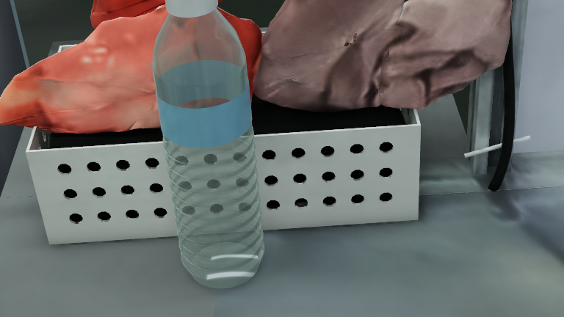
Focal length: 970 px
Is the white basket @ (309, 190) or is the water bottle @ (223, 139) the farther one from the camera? the white basket
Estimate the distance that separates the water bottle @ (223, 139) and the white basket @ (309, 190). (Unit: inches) 4.7 inches
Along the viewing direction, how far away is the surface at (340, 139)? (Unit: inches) 25.7 inches
